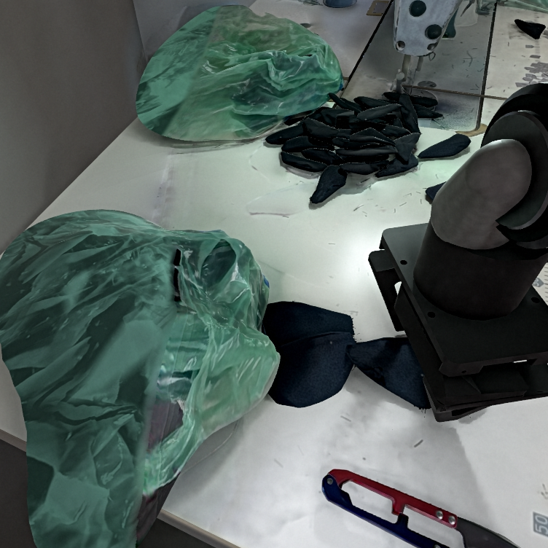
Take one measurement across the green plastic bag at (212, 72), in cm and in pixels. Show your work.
Real span ≈ 26.5 cm
Edge pixels: (142, 75), (340, 68)
Span in pixels = sqrt((340 - 142)^2 + (75 - 68)^2) = 198 px
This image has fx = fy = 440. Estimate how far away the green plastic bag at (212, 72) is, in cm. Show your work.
Depth = focal length * real span / span in pixels = 440 * 26.5 / 198 = 58.9 cm
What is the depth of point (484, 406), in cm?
27.3
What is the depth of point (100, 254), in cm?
33.7
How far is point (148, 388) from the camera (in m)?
0.263
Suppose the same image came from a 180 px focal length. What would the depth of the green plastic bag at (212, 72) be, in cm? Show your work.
Depth = focal length * real span / span in pixels = 180 * 26.5 / 198 = 24.1 cm
